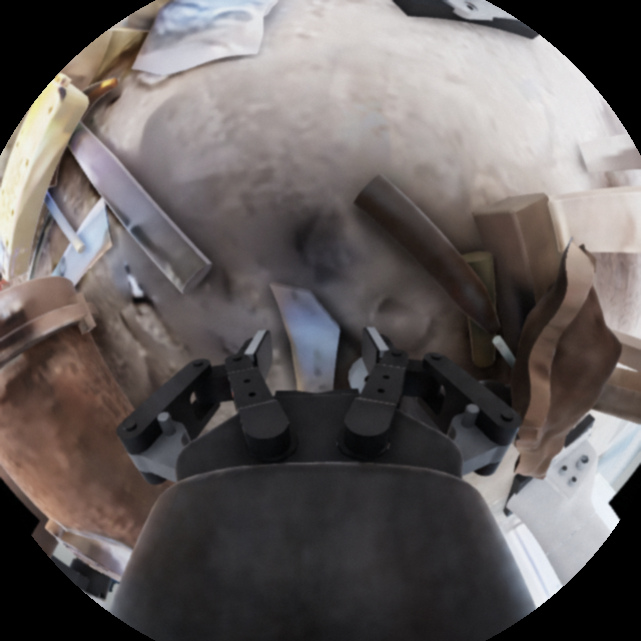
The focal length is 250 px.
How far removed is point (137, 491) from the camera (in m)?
0.102

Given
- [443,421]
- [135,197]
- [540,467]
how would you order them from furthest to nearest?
[540,467] → [135,197] → [443,421]

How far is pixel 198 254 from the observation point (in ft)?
0.430

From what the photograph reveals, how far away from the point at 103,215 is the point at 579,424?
70.2 cm

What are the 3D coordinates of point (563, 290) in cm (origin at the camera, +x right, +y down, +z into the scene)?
(12.1, -1.5, 8.1)

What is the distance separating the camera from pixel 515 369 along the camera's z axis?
123 millimetres

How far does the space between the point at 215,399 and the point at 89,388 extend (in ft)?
0.308

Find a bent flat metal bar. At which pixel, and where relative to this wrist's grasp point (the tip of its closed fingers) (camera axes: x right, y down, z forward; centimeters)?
[315, 328], offset (-0.1, -1.0, 0.4)

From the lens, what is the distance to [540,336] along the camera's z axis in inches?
3.84

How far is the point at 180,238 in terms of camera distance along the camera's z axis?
12.6 centimetres

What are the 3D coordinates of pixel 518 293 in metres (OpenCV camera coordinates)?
(0.140, -0.019, 0.136)

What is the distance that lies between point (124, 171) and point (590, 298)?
1.065 feet

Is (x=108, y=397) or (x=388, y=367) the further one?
(x=108, y=397)

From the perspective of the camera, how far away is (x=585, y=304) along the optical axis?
0.095 m

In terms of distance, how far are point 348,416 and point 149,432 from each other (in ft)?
0.213

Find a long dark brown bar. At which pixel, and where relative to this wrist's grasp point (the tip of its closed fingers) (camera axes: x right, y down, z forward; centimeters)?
(389, 200), offset (3.9, -7.9, -3.6)

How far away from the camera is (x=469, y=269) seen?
0.411 ft

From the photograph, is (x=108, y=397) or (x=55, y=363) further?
(x=108, y=397)

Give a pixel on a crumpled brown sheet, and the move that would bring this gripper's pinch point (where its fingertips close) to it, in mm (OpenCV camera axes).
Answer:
[555,375], offset (156, 21, -47)

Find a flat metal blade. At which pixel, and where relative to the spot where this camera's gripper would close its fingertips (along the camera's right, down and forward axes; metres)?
[90, 228], offset (-0.185, -0.090, -0.025)

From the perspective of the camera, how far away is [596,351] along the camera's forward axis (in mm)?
86
